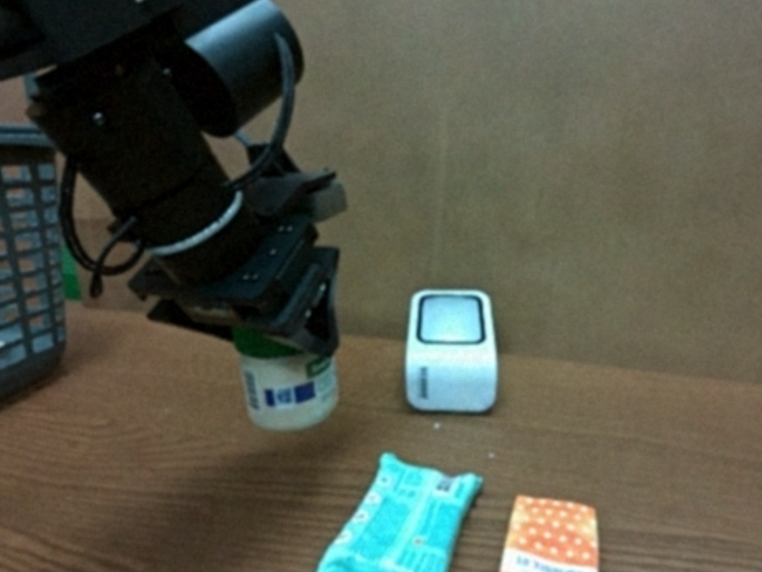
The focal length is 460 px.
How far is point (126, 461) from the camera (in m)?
0.384
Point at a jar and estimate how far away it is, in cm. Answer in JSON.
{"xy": [289, 398], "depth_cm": 30.6}
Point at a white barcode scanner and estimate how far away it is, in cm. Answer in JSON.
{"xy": [454, 335], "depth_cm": 46.1}
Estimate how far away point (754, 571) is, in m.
0.278
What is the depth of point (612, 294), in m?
0.517
